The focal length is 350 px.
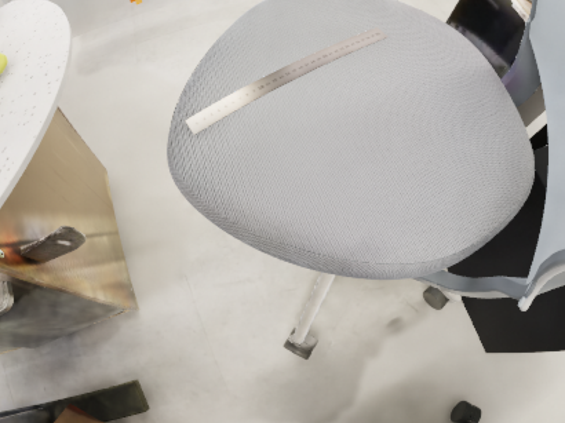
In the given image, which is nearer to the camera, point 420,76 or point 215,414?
point 420,76

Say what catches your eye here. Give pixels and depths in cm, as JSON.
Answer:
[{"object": "metal ruler", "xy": [305, 68], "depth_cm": 42.7}]

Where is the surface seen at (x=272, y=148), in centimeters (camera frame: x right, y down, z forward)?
(-1.2, -7.0, 38.7)

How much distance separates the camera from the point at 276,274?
0.81 metres

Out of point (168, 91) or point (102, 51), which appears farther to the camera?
point (102, 51)

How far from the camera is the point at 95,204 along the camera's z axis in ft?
2.36

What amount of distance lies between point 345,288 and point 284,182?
0.49 meters

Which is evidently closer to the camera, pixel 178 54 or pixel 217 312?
pixel 217 312

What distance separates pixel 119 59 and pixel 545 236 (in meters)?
1.23

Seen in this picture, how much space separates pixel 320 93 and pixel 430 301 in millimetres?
584

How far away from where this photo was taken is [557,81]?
0.35m

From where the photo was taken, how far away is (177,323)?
757 millimetres

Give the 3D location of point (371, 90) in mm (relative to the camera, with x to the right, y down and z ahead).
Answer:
(111, -154, 418)

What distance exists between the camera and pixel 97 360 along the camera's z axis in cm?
71.4

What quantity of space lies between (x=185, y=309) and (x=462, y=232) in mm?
625

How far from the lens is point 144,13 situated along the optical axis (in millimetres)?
1122

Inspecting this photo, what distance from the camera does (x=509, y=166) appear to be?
0.39 meters

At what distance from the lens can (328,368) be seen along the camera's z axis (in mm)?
731
